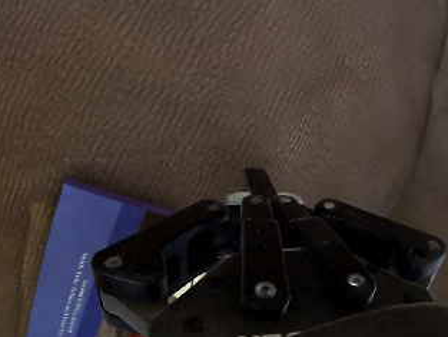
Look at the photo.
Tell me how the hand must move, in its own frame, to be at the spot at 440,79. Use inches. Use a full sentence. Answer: In the end effector's own frame, reaching the spot at 440,79 takes a move of 8.6 in to the right, 2.5 in up and 3.7 in forward.
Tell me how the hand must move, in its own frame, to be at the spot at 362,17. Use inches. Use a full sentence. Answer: In the end effector's own frame, reaching the spot at 362,17 takes a move of 3.3 in to the right, 4.1 in up and 1.6 in forward.
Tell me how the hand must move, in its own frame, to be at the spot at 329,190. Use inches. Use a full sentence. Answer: In the end effector's own frame, reaching the spot at 329,190 takes a move of 2.7 in to the right, 0.9 in down and 1.5 in forward.
